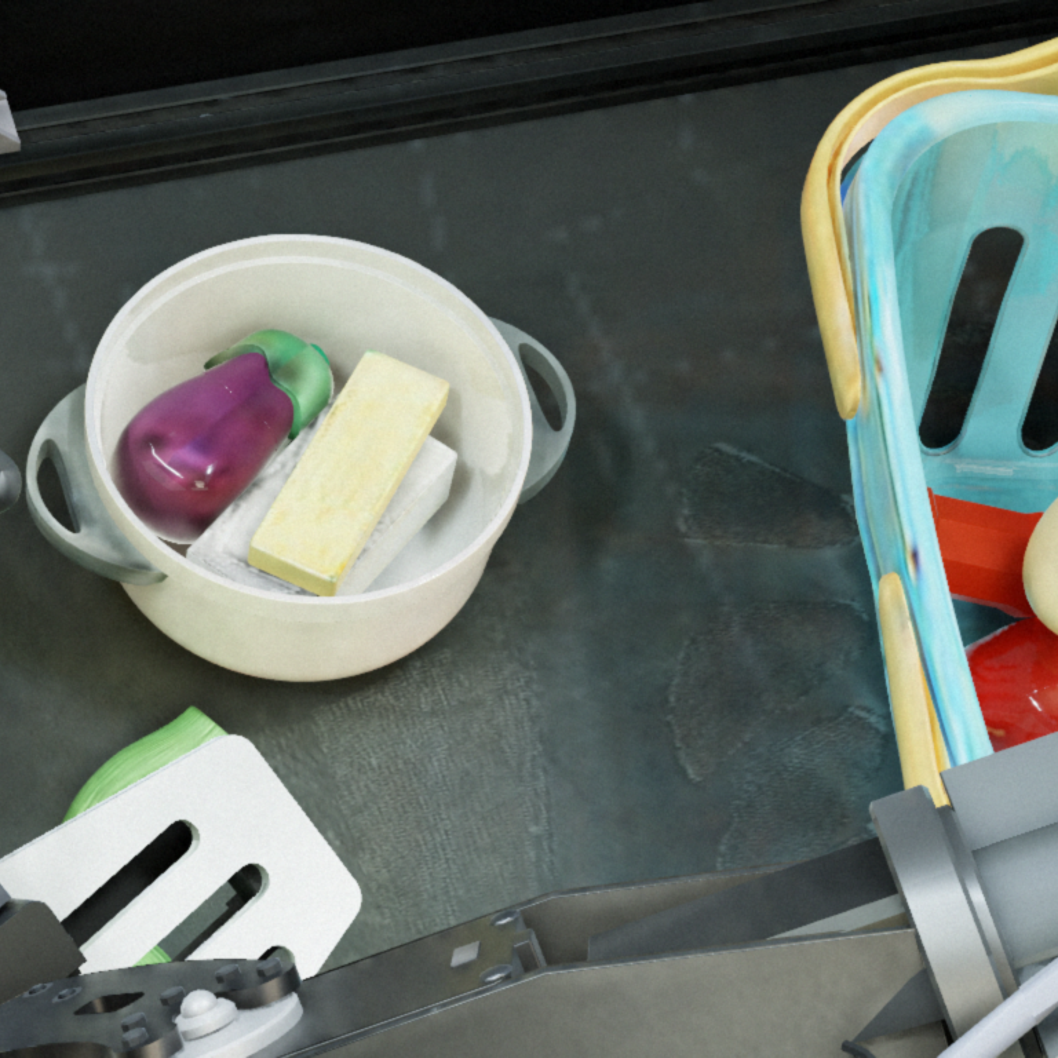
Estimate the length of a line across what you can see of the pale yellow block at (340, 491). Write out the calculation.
True size ≈ 4.2 cm
Edges: (288, 445), (403, 548)
Size in the image = √((403 − 288)² + (548 − 445)²) = 154 px
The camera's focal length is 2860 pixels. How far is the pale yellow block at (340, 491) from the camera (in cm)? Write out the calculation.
Depth = focal length × true size / size in the image = 2860 × 4.2 / 154 = 78.0 cm
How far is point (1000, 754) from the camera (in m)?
0.384
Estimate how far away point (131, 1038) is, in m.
0.390
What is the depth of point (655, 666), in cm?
77.1
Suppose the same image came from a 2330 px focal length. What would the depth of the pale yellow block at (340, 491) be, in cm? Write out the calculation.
Depth = focal length × true size / size in the image = 2330 × 4.2 / 154 = 63.5 cm
